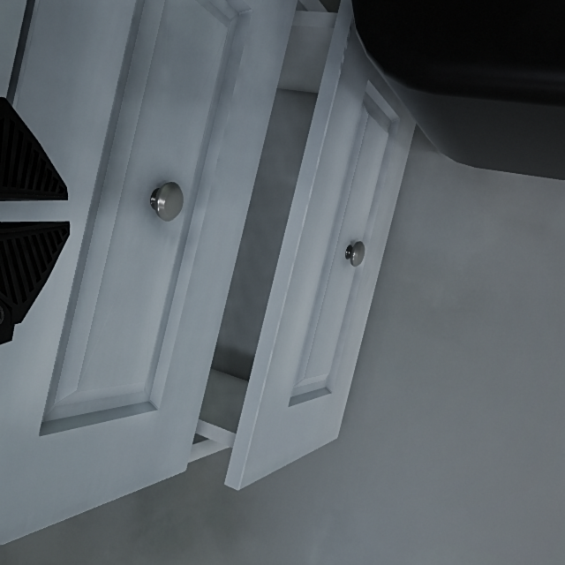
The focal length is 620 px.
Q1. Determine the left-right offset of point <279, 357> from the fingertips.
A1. 6.8 cm right.

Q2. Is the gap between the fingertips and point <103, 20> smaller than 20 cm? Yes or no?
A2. Yes.

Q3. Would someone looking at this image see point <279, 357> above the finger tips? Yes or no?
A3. No.

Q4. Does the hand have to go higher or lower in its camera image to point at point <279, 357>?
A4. Down.

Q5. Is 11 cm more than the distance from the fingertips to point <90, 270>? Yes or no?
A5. No.

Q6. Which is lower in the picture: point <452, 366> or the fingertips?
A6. Point <452, 366>.

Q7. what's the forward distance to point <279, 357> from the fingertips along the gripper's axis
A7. About 26.9 cm.

